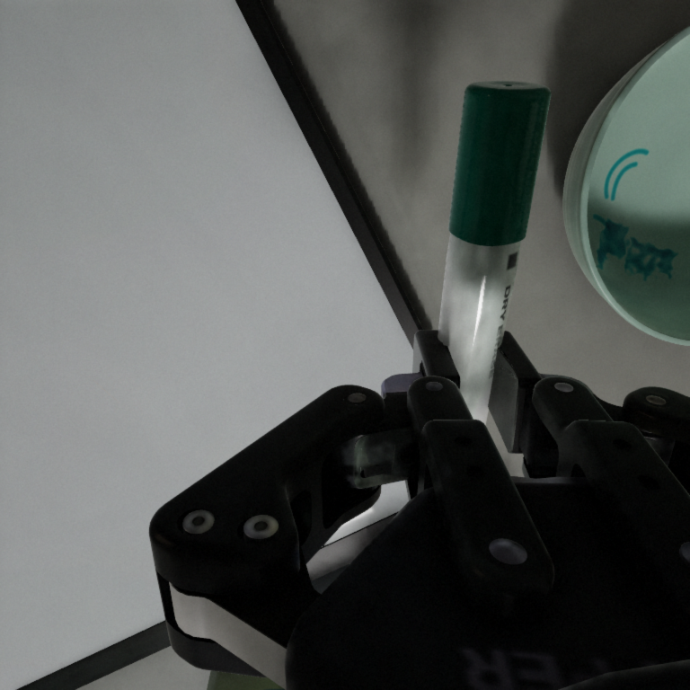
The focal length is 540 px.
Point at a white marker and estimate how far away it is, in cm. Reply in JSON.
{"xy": [490, 293], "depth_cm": 14.0}
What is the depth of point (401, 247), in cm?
31.6
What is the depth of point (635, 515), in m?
0.079
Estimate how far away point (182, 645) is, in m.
0.088
